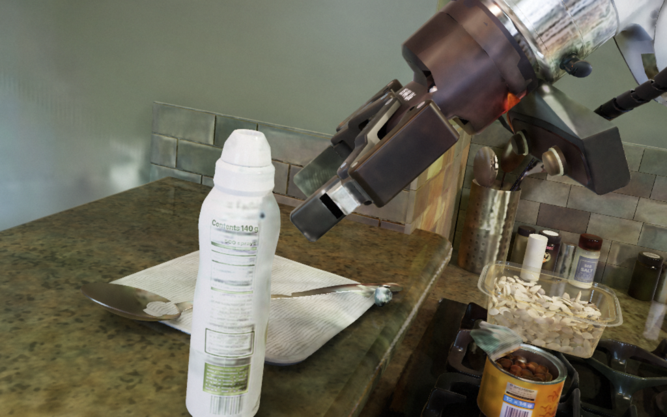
Prompt: Quick question, how long is the dark jar near 641,290?
Response: 7.2cm

Prompt: How far are the metal utensil holder near 483,236 and the serving spoon near 109,298 from each other?
Response: 84.8cm

Prompt: Camera-wise, the serving spoon near 109,298 or the white spray bottle near 232,227, which is closer?
Response: The white spray bottle

